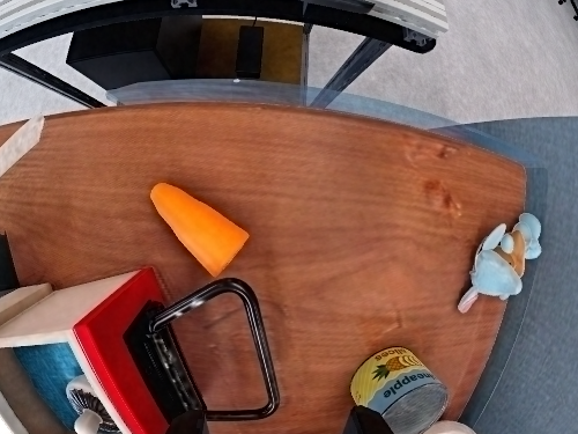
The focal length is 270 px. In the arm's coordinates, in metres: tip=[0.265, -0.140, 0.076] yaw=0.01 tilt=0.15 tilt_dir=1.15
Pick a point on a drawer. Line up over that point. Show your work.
Drawer: at (131, 379)
Spot straight below the gripper: (266, 353)
Gap right in the image ≈ -0.065 m
Gap up in the image ≈ 0.007 m (as if seen from straight overhead; perspective puts the point's pixel below the landing spot)
Image right, in the arm's axes = (cos(yaw), sin(yaw)) = (cos(0.01), sin(0.01)) = (1.000, 0.010)
Image up, in the arm's axes = (-sin(yaw), cos(yaw)) = (-0.010, 1.000)
Move = gap right × image right + gap up × image up = -0.065 × (1.000, 0.010) + 0.007 × (-0.010, 1.000) = (-0.065, 0.006) m
Target = tip + move = (0.265, -0.140) + (-0.065, 0.006) = (0.200, -0.134) m
Distance to move = √((-0.065)² + 0.006²) = 0.065 m
Already lined up (within 0.02 m)? 0.065 ≥ 0.02, so no
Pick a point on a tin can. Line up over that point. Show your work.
Tin can: at (408, 397)
Spot straight below the gripper: (266, 353)
Gap right in the image ≈ 0.094 m
Gap up in the image ≈ -0.041 m
Image right, in the arm's axes = (cos(yaw), sin(yaw)) = (cos(0.01), sin(0.01)) = (1.000, 0.010)
Image up, in the arm's axes = (-sin(yaw), cos(yaw)) = (-0.010, 1.000)
Move = gap right × image right + gap up × image up = 0.094 × (1.000, 0.010) + (-0.041) × (-0.010, 1.000) = (0.094, -0.040) m
Target = tip + move = (0.265, -0.140) + (0.094, -0.040) = (0.359, -0.180) m
Distance to move = √(0.094² + (-0.040)²) = 0.102 m
Already lined up (within 0.02 m)? 0.102 ≥ 0.02, so no
